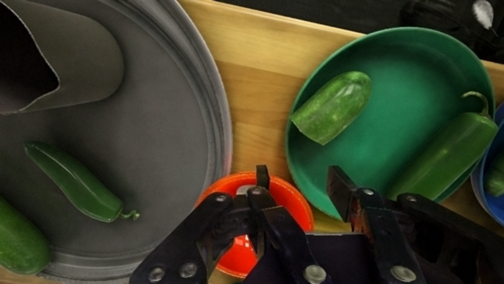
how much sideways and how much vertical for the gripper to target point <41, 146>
Left by 23.3 cm; up by 0.5 cm

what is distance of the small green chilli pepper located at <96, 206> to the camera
22.7 cm

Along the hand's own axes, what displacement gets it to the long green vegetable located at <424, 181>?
Right by 12.4 cm; down by 2.3 cm; forward by 3.6 cm

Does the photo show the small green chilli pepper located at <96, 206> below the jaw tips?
Yes

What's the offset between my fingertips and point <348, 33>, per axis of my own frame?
Right by 5.3 cm; up by 10.5 cm; forward by 7.1 cm

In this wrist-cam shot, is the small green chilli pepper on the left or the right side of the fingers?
Left

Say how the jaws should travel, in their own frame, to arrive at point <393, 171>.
Right by 11.5 cm; down by 2.8 cm; forward by 6.7 cm

